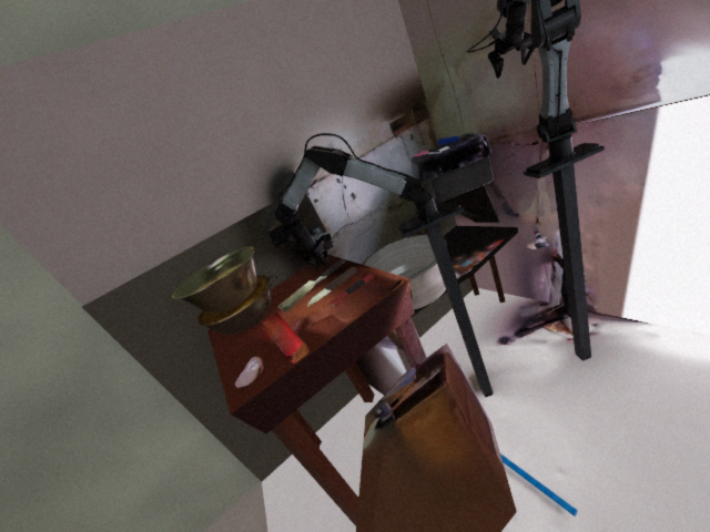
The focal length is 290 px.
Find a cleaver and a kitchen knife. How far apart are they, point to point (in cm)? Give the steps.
Cleaver: at (292, 298), depth ≈ 111.2 cm
Kitchen knife: at (324, 292), depth ≈ 103.3 cm
Gap across the image ≈ 13.5 cm
Depth gap = 111.2 − 103.3 = 7.9 cm
Total distance = √(gap across the image² + depth gap²) = √(13.5² + 7.9²) = 15.6 cm
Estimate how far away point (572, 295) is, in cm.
117.4
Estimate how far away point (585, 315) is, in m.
1.207
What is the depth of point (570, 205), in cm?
99.9
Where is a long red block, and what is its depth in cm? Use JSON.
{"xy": [301, 350], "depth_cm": 77.0}
